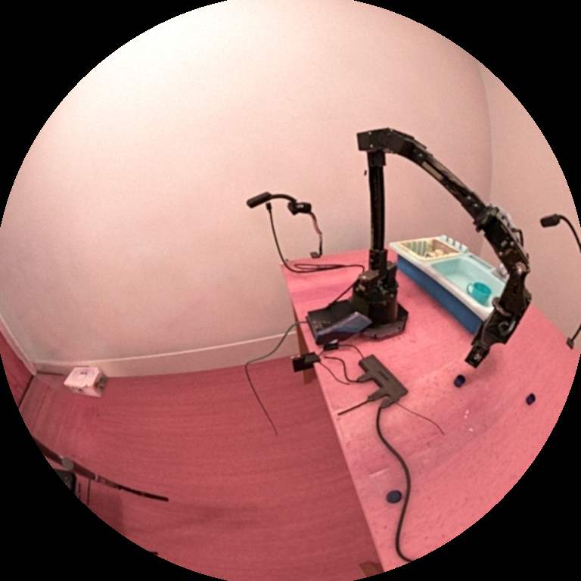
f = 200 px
- What's the camera's distance to the rack @ (441, 253)? (in centimetres)
- Roughly 56 centimetres
- What's the camera's distance to the blue slab @ (332, 331)? (in centimetres)
- Roughly 35 centimetres
- What's the camera's distance to the teal cup @ (483, 290)? (in centimetres)
- Roughly 39 centimetres
- What's the camera's distance to the spot at pixel (116, 427)? (in centimetres)
- Roughly 80 centimetres
- What's the camera's distance to the spot at pixel (281, 419)? (in centimetres)
- Roughly 93 centimetres
- What's the camera's distance to the spot at pixel (176, 441)? (in centimetres)
- Roughly 80 centimetres
- Need depth of the spot at pixel (166, 378) from the camera. (in centimetres)
- Roughly 119 centimetres
- How far does the camera sit from the spot at pixel (184, 468)? (in centimetres)
- Roughly 67 centimetres
